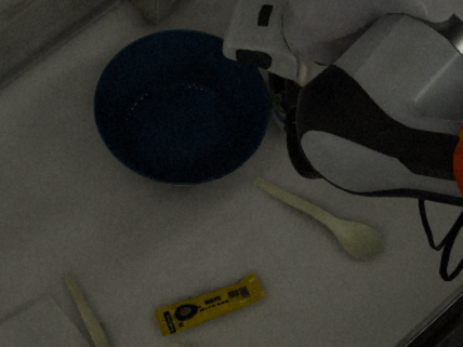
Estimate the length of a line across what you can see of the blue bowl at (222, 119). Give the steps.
True span ≈ 17.3 cm
Edge pixels: (116, 54), (245, 162)
Span in the image = √((245 − 116)² + (162 − 54)²) = 168 px
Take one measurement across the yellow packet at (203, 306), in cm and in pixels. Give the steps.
True span ≈ 10.7 cm
Edge pixels: (159, 324), (260, 285)
Span in the image = √((260 − 159)² + (324 − 285)²) = 108 px
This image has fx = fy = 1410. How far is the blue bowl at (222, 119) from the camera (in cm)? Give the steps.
Distance = focal length × true span / span in the image = 1410 × 17.3 / 168 = 145.2 cm
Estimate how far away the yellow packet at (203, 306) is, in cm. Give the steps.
Distance = focal length × true span / span in the image = 1410 × 10.7 / 108 = 139.7 cm
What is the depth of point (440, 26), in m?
1.001
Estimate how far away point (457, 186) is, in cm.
93.9
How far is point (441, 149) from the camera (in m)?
0.926
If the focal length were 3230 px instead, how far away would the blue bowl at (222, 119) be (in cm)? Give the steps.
Distance = focal length × true span / span in the image = 3230 × 17.3 / 168 = 332.6 cm
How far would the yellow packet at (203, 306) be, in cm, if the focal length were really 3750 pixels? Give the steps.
Distance = focal length × true span / span in the image = 3750 × 10.7 / 108 = 371.5 cm
